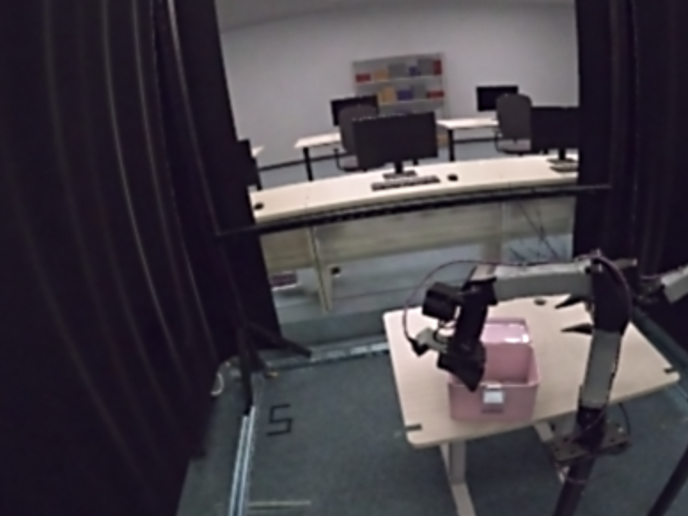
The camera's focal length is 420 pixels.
How far into the scene is the spot at (224, 98), counting from the camera in metres?
1.85 metres
Compared with the spot at (185, 272), is the spot at (674, 373) farther from the camera? (yes/no)
no
How far away from the viewer does the spot at (644, 48) sit in metres?
1.47 metres
Is the spot at (664, 153) farther from the camera than the spot at (532, 387), or is it the other way around?
the spot at (664, 153)
I'd like the distance from the camera to the spot at (632, 107). (in metres)
1.82 metres
